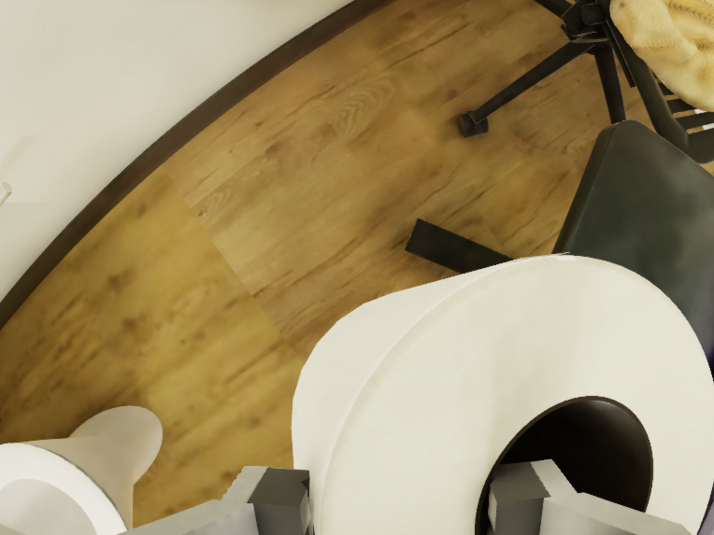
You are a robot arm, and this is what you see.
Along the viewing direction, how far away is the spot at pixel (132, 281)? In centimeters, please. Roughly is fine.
98
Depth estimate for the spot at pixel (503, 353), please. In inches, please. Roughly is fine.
3
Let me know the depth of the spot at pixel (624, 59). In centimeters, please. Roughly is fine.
45
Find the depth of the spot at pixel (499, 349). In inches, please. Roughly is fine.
3
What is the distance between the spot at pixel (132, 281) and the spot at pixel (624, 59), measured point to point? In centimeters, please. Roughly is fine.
104
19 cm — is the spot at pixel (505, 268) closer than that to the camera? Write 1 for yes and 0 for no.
1
